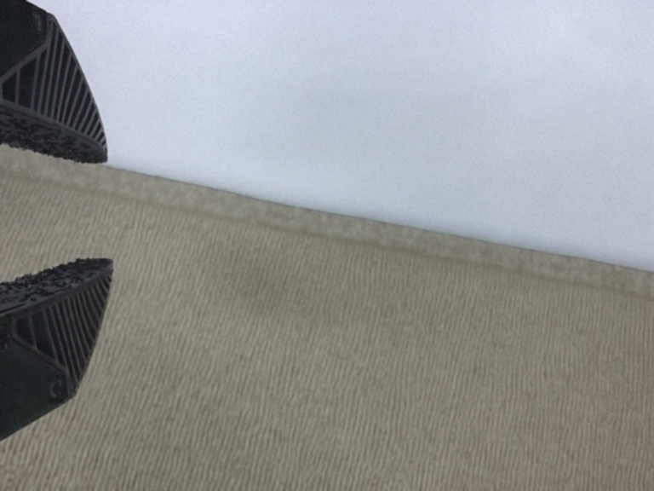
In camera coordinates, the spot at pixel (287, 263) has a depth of 0.25 m.
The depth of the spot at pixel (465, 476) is 0.25 m.
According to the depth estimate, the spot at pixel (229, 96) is 0.27 m from the camera.
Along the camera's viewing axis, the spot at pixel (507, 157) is 0.28 m out.
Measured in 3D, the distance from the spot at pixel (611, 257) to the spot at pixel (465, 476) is 0.12 m.
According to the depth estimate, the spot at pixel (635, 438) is 0.26 m from the camera.
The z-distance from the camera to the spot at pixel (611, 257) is 0.28 m.
